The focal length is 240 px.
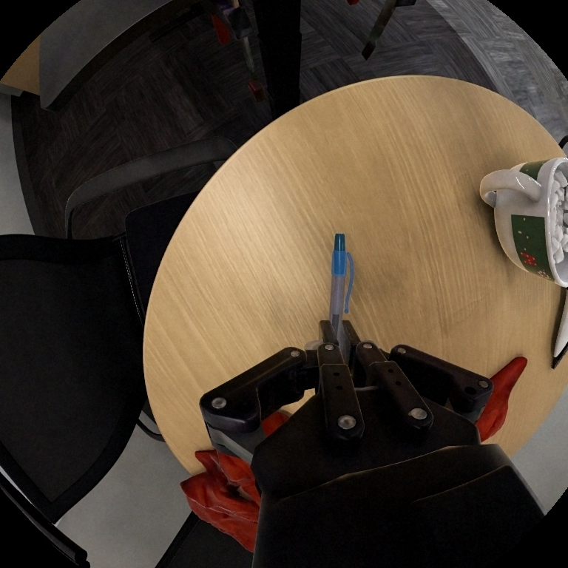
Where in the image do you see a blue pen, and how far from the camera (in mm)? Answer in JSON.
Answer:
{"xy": [336, 317], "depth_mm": 156}

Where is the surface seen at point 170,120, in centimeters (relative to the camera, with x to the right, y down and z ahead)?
(-46.8, -67.2, 75.6)

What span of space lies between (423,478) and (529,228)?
0.216 m

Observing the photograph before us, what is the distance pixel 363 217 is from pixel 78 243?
1.528 feet

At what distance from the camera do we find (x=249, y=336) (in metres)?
0.225

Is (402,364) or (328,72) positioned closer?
(402,364)

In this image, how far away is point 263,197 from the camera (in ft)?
0.626

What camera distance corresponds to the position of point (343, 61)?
2.192ft

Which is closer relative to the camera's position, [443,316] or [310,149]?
[310,149]

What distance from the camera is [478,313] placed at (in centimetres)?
21.3

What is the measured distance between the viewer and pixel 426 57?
2.027ft

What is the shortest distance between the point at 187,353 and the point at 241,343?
6.2cm

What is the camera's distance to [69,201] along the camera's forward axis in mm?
283

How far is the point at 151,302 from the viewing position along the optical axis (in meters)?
0.219

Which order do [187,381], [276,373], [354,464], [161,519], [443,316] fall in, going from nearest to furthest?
1. [354,464]
2. [276,373]
3. [443,316]
4. [187,381]
5. [161,519]

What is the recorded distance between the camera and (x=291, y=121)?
17.2 centimetres

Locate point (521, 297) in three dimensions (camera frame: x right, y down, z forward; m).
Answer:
(0.310, 0.018, 0.206)

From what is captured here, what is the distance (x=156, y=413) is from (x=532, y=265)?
461 millimetres
